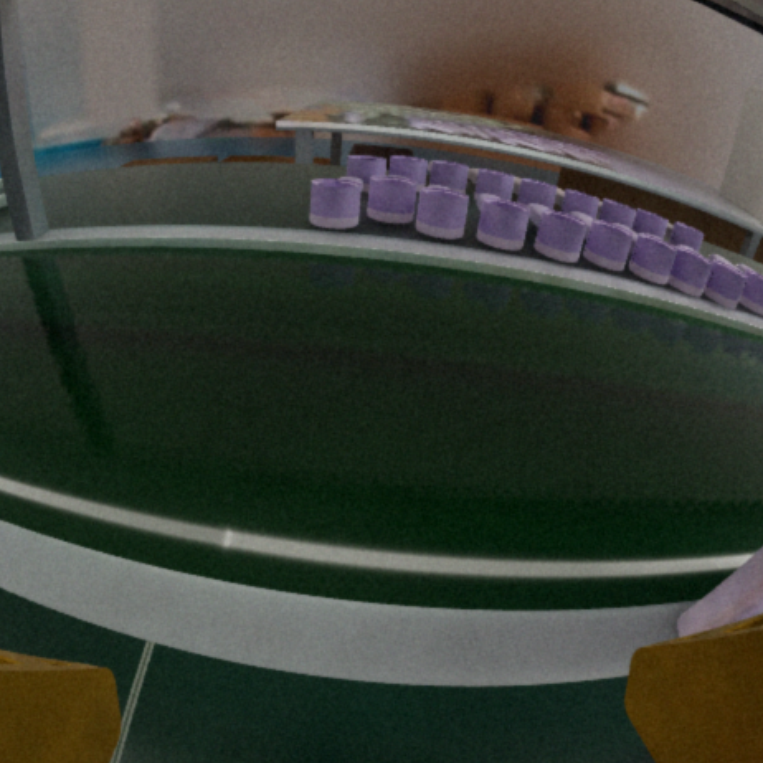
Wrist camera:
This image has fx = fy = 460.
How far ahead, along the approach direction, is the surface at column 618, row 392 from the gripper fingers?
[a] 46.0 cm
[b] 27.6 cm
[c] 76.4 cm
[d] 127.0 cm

[b] 27.6 cm

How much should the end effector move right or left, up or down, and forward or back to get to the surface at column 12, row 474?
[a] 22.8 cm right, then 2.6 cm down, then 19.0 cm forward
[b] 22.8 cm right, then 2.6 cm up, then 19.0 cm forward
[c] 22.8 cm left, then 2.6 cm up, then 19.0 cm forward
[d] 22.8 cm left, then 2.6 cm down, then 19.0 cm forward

[c] 22.8 cm left, then 2.6 cm up, then 19.0 cm forward

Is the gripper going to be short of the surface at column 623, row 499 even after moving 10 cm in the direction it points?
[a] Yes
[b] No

[a] Yes

